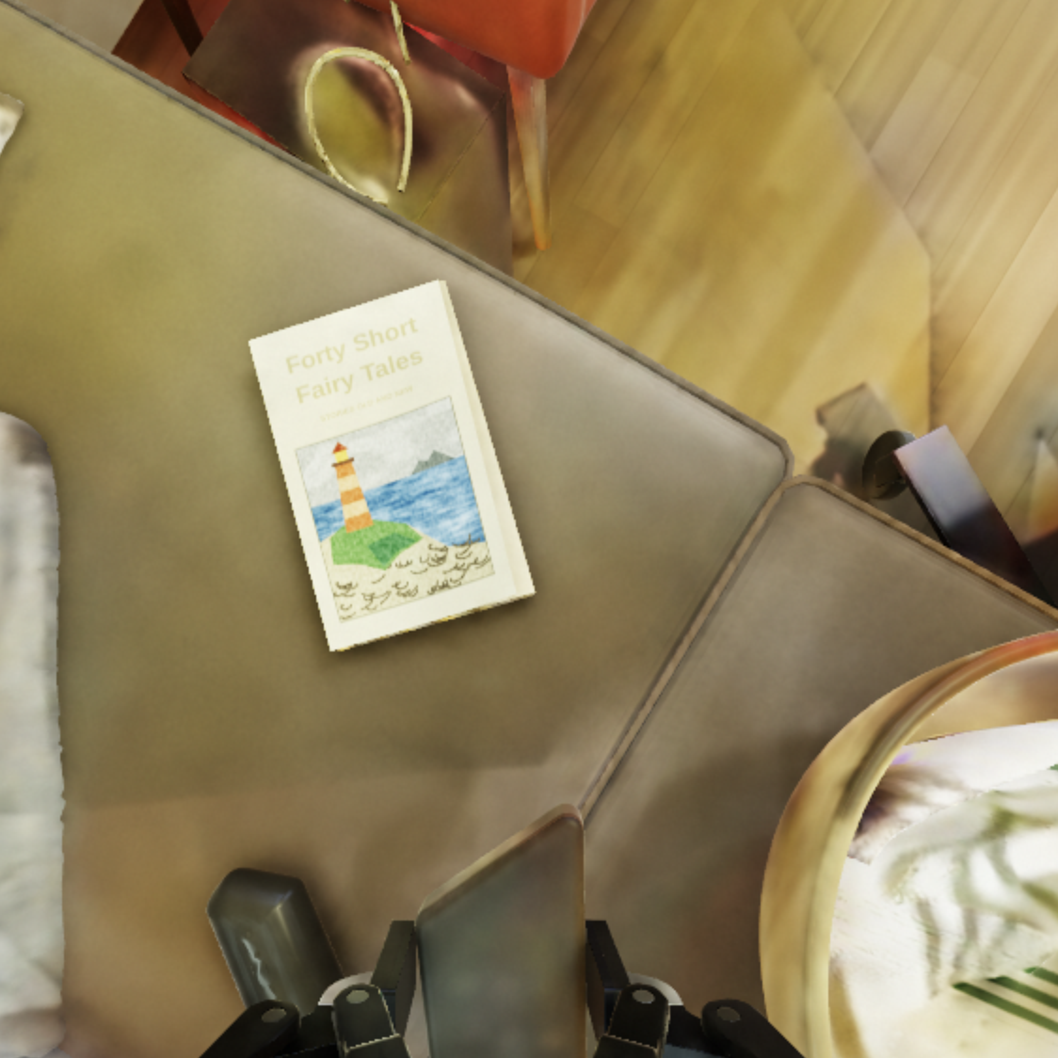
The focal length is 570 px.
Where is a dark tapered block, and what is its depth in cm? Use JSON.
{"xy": [499, 1015], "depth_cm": 16.9}
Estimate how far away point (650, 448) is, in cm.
35.4
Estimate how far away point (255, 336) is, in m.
0.373
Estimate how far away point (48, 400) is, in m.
0.380
